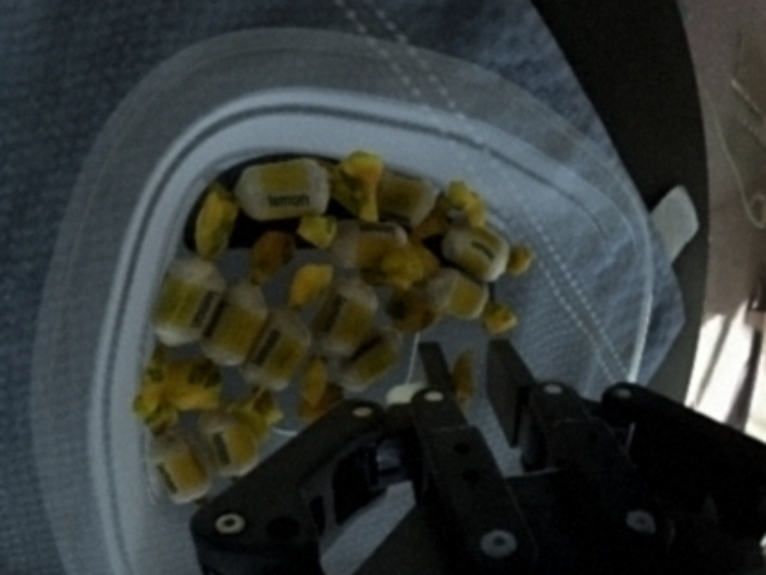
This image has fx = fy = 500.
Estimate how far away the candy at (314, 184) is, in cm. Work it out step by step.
Physical span ≈ 4.7 cm
Endpoints: (209, 183), (376, 186)
Span in pixels = √((376 − 209)² + (186 − 183)²) = 167 px
Distance = focal length × physical span / span in pixels = 500 × 4.7 / 167 = 14.1 cm
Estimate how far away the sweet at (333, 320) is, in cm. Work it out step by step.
Physical span ≈ 1.6 cm
Endpoints: (318, 308), (359, 341)
Span in pixels = √((359 − 318)² + (341 − 308)²) = 53 px
Distance = focal length × physical span / span in pixels = 500 × 1.6 / 53 = 15.1 cm
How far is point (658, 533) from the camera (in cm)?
6.5
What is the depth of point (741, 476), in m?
0.078
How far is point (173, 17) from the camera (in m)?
0.115
